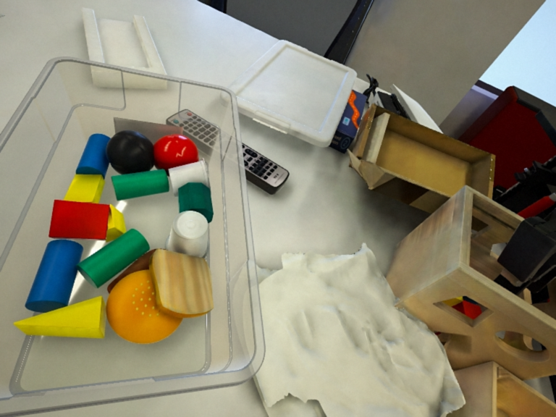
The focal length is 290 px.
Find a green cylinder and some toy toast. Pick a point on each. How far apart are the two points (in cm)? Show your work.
Green cylinder: at (132, 184), depth: about 33.8 cm
Toy toast: at (175, 288), depth: about 27.7 cm
Gap in the image plane: about 12.8 cm
Depth gap = 33.8 - 27.7 = 6.1 cm
Total distance = sqrt(gap in the image plane^2 + depth gap^2) = sqrt(12.8^2 + 6.1^2) = 14.2 cm
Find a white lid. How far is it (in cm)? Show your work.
Position in the image: (308, 90)
Edge pixels: (246, 70), (343, 111)
Size in the image = sqrt((343 - 246)^2 + (111 - 70)^2) = 105 px
Real size: about 20.3 cm
Distance = focal length * real size / size in the image = 290 * 20.3 / 105 = 56.1 cm
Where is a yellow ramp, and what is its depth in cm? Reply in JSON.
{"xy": [89, 322], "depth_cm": 23.9}
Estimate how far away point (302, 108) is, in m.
0.53
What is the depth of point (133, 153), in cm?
34.1
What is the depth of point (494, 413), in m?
0.26
